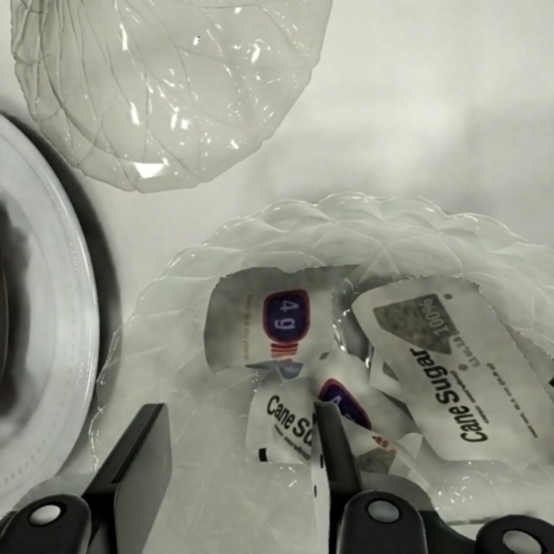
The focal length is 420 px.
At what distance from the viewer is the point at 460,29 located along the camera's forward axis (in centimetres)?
12.3

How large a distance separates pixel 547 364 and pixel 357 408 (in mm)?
52

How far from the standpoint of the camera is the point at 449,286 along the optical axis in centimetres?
10.1

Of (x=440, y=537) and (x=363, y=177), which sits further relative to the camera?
(x=363, y=177)

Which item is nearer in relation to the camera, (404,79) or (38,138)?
(404,79)

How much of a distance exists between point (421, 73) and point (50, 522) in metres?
0.14

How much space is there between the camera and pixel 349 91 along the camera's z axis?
5.25 inches

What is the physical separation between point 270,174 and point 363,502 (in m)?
0.11

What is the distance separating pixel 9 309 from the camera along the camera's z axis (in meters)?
0.18

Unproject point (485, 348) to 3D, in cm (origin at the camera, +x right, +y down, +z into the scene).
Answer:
(5.1, 1.7, 10.2)

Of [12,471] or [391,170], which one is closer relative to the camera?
[391,170]

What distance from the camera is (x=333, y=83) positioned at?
135mm

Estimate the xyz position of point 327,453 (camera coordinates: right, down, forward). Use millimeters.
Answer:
(10, 35, 83)

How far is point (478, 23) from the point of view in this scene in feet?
0.40

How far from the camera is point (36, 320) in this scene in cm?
17.6

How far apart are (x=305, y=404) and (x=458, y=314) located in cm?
5.3

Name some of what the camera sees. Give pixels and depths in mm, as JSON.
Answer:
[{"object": "paper packet", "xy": [251, 300], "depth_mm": 112}, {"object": "flat white sachet", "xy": [500, 390], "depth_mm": 103}]

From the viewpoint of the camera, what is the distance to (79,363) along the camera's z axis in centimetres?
15.8
